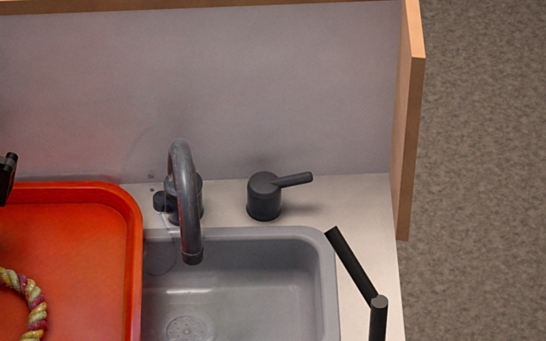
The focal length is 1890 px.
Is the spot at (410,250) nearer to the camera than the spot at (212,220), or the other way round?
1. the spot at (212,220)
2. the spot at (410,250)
1.
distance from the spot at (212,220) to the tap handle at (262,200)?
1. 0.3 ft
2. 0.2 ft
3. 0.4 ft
2.
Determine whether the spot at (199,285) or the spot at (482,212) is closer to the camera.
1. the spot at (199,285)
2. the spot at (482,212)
1.
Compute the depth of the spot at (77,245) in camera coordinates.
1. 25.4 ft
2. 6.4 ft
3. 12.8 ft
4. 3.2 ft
2.
